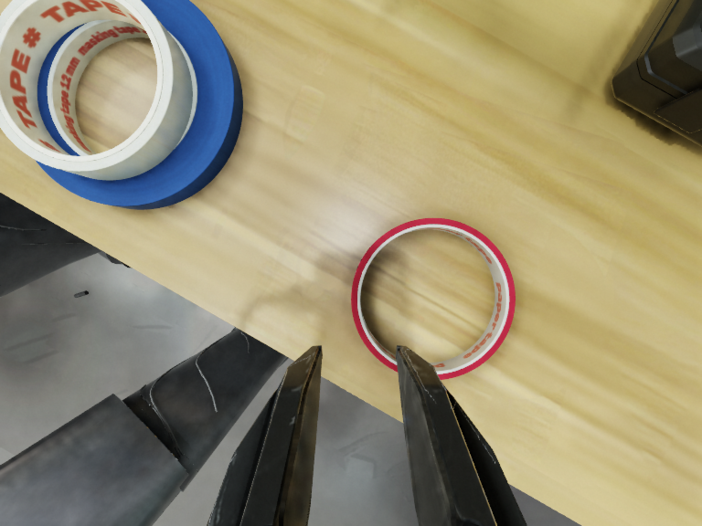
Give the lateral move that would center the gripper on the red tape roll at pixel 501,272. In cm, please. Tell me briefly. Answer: 7.5 centimeters to the right or so.
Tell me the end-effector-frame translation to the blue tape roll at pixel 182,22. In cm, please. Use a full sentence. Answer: Move 9.0 centimeters to the left, 12.5 centimeters up and 10.1 centimeters forward.
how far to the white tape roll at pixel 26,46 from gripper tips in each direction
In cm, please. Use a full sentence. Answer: The white tape roll at pixel 26,46 is 16.3 centimeters to the left, 11.2 centimeters up and 8.8 centimeters forward.
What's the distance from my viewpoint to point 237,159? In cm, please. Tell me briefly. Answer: Somewhere near 14.9 centimeters.
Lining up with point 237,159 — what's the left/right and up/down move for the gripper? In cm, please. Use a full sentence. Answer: Move the gripper 6.8 centimeters to the left and 6.0 centimeters up.
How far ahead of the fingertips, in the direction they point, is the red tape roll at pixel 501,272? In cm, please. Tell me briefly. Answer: About 4.7 centimeters.
